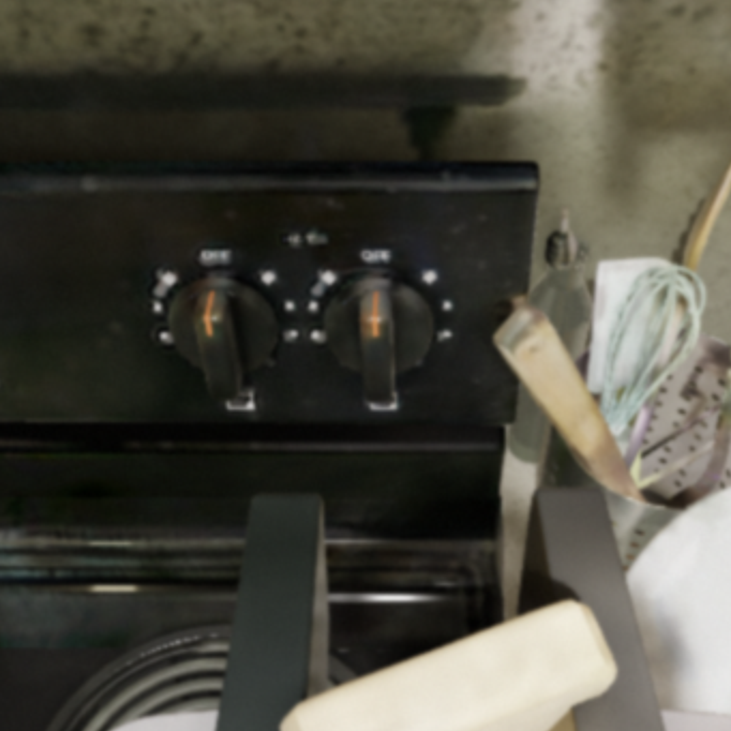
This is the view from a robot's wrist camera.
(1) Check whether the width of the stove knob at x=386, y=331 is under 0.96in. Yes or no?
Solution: No.
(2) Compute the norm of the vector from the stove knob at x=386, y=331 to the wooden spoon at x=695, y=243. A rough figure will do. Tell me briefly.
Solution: Straight line: 7in.
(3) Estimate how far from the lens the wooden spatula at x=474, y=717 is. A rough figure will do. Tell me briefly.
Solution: 3in, roughly.
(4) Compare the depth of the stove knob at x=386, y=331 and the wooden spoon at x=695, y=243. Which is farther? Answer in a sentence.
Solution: I think the wooden spoon.
